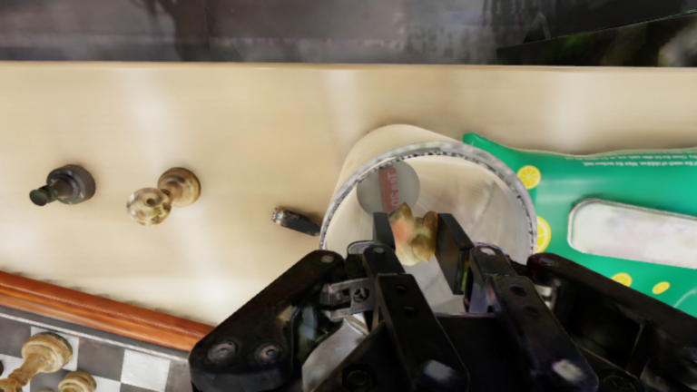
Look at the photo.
**Question:** I'd like the distance from the camera to the black usb cable located at (307, 226). I need it in centimetres.
**Answer:** ~27.3 cm.

**Question:** What depth does the camera see the point at (144, 385) at? I need it in centimetres.
**Answer:** ~31.5 cm.

**Question:** Could you estimate how far the point at (568, 284) is from the camera? I need it in centimetres.
**Answer:** ~10.7 cm.

**Question:** camera distance: the point at (614, 96) less than the point at (630, 308)?
**Answer:** No.

**Question:** Depth estimate for the point at (145, 162), please. I need it in centimetres.
**Answer:** ~26.7 cm.

**Question:** What is the true 3D distance from the point at (630, 308) to the black usb cable located at (307, 226)? I need it in centimetres.
**Answer:** ~21.0 cm.

**Question:** is the point at (555, 164) closer than 10 cm to the camera
**Answer:** No.

